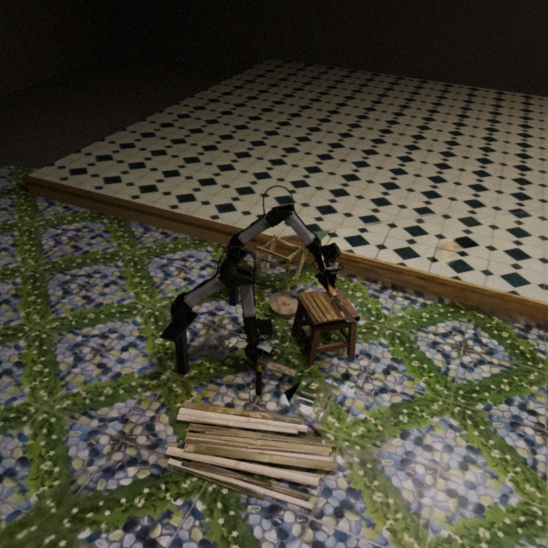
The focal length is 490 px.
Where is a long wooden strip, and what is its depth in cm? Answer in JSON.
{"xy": [212, 451], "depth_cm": 206.0}
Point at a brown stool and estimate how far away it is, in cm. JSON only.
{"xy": [318, 330], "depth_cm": 240.9}
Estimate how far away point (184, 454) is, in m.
2.055
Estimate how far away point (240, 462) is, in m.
2.037
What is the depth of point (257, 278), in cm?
308.2
